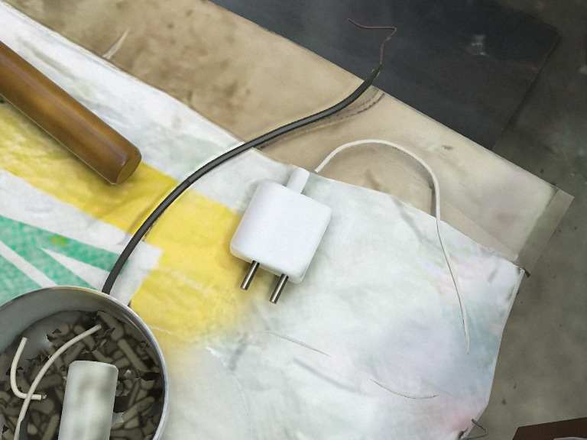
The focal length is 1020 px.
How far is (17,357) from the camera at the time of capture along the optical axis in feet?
1.818

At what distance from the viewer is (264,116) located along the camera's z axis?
66.0 centimetres

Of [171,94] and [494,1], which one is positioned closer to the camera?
[171,94]

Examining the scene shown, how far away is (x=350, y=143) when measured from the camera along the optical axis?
2.118 feet

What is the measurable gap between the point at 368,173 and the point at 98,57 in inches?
7.51

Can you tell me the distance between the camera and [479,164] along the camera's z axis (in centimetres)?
67.1

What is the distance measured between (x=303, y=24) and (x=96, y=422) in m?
0.591

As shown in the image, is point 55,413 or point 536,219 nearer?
point 55,413

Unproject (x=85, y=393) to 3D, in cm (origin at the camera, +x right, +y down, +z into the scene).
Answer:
(-11.2, 9.4, 55.5)

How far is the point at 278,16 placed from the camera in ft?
3.428

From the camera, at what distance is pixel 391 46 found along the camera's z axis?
104.2cm

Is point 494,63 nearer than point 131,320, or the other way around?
point 131,320

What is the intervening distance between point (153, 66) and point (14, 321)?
19.8 cm

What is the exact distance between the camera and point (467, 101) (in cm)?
103.0

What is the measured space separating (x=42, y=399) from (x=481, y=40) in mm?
646

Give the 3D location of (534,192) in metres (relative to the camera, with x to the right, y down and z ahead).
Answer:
(0.158, -0.018, 0.671)

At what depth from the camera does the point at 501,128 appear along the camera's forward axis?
3.361ft
